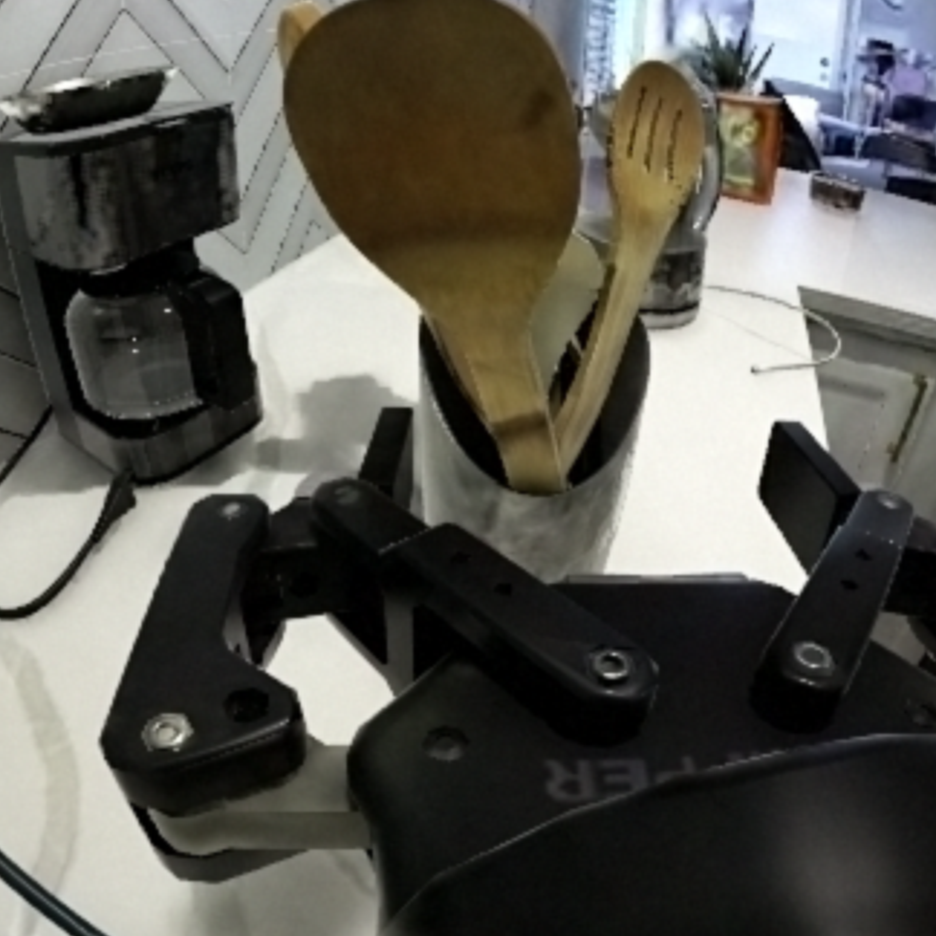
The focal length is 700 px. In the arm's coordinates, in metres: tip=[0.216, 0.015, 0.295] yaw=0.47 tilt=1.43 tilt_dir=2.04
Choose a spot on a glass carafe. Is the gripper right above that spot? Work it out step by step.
Glass carafe: at (186, 325)
Spot straight below the gripper: (518, 804)
Gap right in the image ≈ -0.222 m
Gap up in the image ≈ 0.246 m
Image right, in the arm's axes = (cos(yaw), sin(yaw)) = (cos(0.47), sin(0.47)) = (0.892, 0.453)
Image up, in the arm's axes = (-sin(yaw), cos(yaw)) = (-0.453, 0.892)
Move = gap right · image right + gap up · image up = -0.222 · (0.892, 0.453) + 0.246 · (-0.453, 0.892) = (-0.309, 0.119) m
Target = tip + move = (0.216, 0.015) + (-0.309, 0.119) = (-0.093, 0.134) m
Length of the move = √((-0.309)² + 0.119²) = 0.331 m
Lined up (within 0.02 m)? 0.331 ≥ 0.02, so no
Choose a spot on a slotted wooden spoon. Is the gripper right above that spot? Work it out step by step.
Slotted wooden spoon: at (645, 206)
Spot straight below the gripper: (518, 804)
Gap right in the image ≈ 0.051 m
Gap up in the image ≈ 0.187 m
Image right, in the arm's axes = (cos(yaw), sin(yaw)) = (cos(0.47), sin(0.47)) = (0.892, 0.453)
Image up, in the arm's axes = (-sin(yaw), cos(yaw)) = (-0.453, 0.892)
Move = gap right · image right + gap up · image up = 0.051 · (0.892, 0.453) + 0.187 · (-0.453, 0.892) = (-0.039, 0.190) m
Target = tip + move = (0.216, 0.015) + (-0.039, 0.190) = (0.177, 0.205) m
Length of the move = √((-0.039)² + 0.190²) = 0.194 m
Lined up (within 0.02 m)? 0.194 ≥ 0.02, so no
